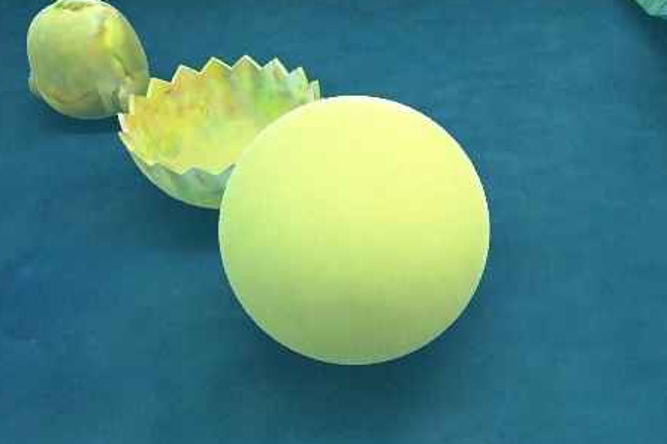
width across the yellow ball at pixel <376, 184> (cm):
4.7
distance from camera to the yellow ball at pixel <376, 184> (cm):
12.7
